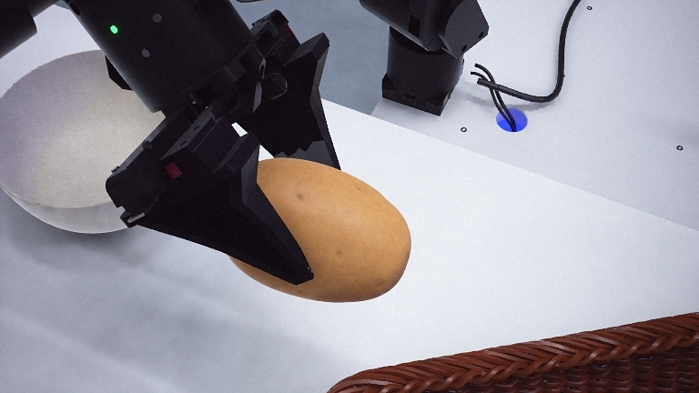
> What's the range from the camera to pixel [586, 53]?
67.9 cm
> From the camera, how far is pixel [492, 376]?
41.9 cm
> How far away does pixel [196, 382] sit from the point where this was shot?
48.9 cm
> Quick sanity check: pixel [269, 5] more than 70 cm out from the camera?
yes
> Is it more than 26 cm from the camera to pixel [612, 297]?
yes
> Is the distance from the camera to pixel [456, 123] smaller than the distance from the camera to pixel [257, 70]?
no
